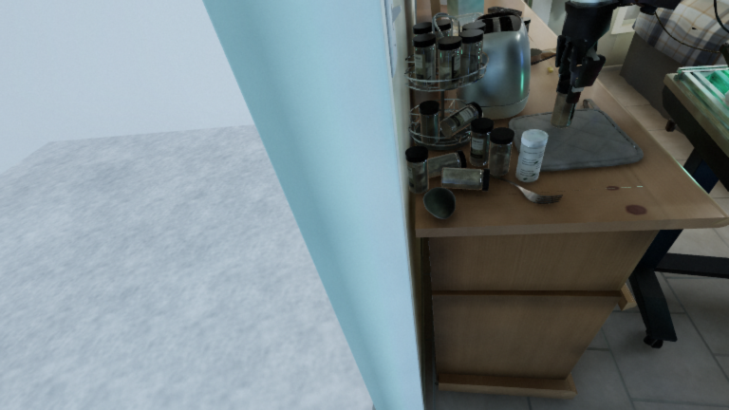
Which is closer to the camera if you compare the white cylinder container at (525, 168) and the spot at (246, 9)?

the spot at (246, 9)

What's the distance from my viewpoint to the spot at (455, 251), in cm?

around 68.6 cm

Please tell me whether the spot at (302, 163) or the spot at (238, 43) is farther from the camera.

the spot at (302, 163)

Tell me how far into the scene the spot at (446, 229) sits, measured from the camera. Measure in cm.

around 57.7 cm

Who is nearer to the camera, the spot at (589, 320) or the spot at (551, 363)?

the spot at (589, 320)

